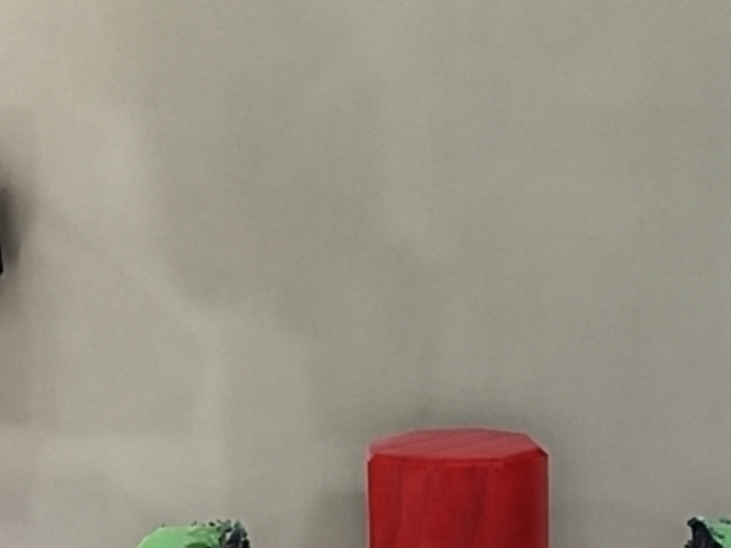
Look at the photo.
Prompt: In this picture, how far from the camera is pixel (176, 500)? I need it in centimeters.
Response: 14.4

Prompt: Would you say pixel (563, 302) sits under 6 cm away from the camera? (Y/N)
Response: N

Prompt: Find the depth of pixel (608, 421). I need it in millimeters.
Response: 138

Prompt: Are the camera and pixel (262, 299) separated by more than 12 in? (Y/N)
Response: N

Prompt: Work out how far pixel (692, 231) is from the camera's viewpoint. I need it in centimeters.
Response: 13.6

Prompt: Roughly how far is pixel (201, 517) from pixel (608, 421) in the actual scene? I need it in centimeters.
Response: 5.9

